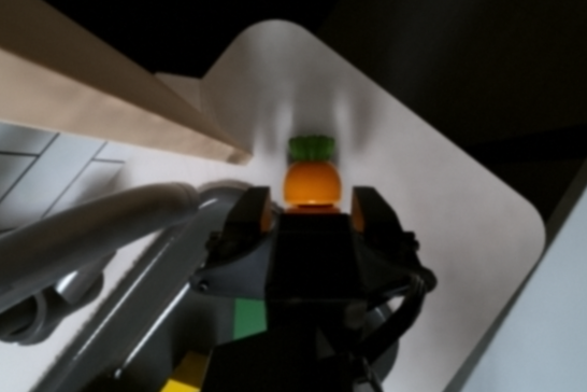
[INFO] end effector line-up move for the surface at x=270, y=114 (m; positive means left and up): (0.029, 0.036)
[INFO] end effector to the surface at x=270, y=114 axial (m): 0.055
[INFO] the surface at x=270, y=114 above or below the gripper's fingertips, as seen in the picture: above
